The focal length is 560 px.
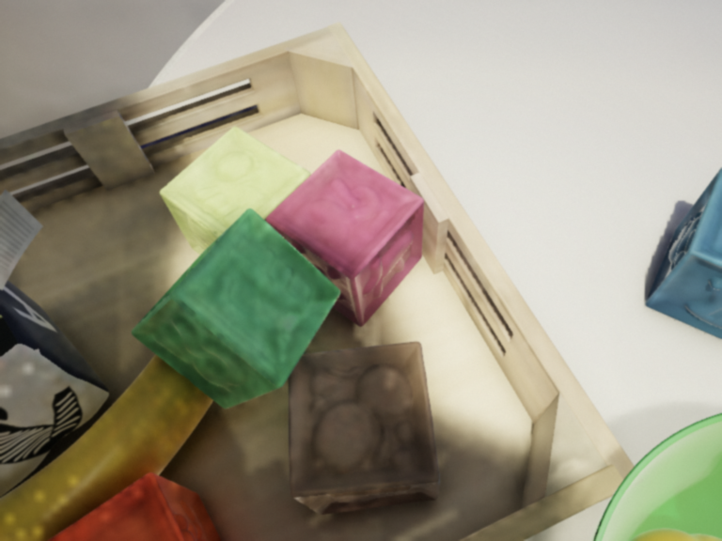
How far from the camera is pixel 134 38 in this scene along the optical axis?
2.921 feet

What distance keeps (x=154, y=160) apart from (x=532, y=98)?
0.24m

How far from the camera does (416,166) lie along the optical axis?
0.27 metres

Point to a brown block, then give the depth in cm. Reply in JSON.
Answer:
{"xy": [373, 456], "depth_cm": 20.7}

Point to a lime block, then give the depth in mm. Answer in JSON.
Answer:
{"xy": [244, 177], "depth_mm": 276}

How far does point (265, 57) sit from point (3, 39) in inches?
29.33

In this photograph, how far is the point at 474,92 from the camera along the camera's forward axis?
36.6 cm

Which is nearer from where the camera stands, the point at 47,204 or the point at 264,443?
the point at 264,443

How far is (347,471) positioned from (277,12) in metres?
0.35

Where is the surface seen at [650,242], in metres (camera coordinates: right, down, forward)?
(0.156, -0.015, 0.303)

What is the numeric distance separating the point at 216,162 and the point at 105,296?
0.325ft

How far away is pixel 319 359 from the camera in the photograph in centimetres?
22.5

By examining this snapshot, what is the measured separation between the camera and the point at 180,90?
0.31 meters

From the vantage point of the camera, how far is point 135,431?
0.758 feet

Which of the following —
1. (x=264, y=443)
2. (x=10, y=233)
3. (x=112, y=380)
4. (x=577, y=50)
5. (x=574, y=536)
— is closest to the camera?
(x=10, y=233)

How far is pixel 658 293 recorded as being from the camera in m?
0.27

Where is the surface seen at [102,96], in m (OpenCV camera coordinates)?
(-0.445, -0.300, 0.965)

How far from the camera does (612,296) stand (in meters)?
0.29

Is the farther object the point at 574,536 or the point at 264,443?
the point at 264,443
